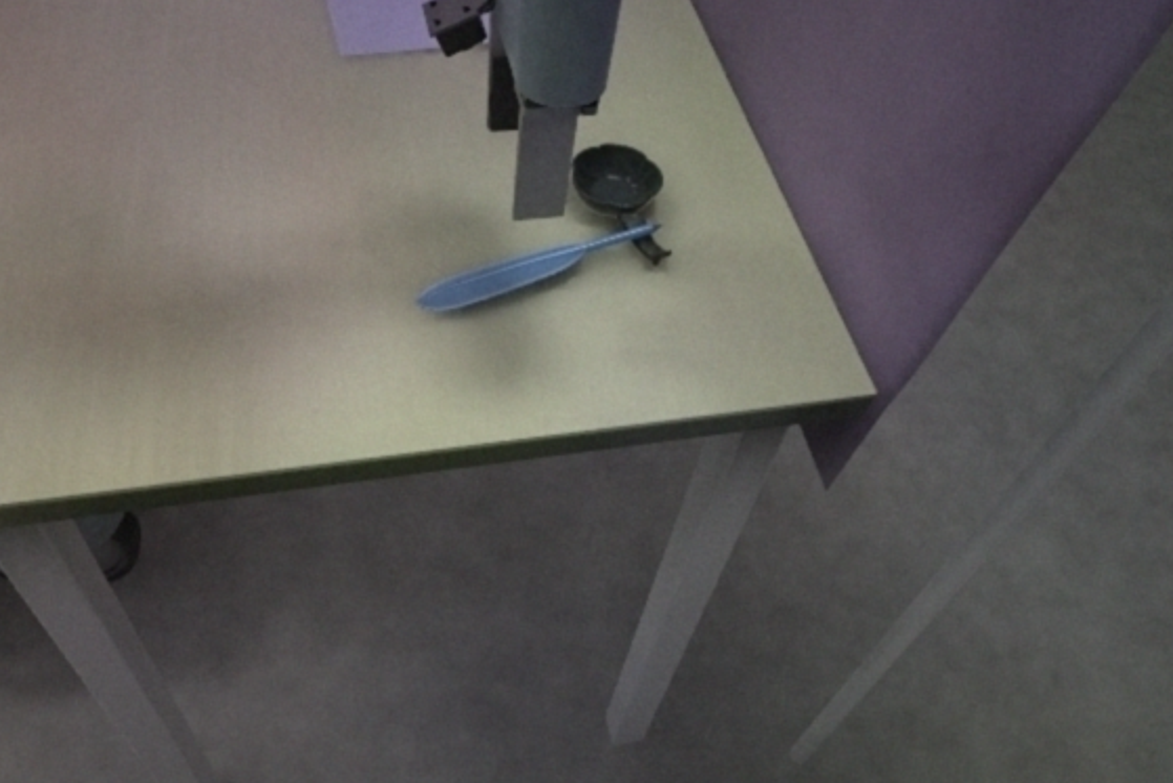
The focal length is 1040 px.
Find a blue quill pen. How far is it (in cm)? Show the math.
Location: (439, 299)
Endpoints: (417, 305), (658, 224)
Size in pixels = sqrt((658 - 417)^2 + (305 - 224)^2) = 254 px
Actual size ≈ 17.7 cm
Distance from the camera = focal length * actual size / size in pixels = 1040 * 17.7 / 254 = 72.5 cm
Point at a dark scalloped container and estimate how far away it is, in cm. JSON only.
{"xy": [622, 168], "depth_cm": 76.4}
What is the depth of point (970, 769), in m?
1.295
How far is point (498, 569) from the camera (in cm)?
140.0
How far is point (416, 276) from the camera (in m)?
0.699
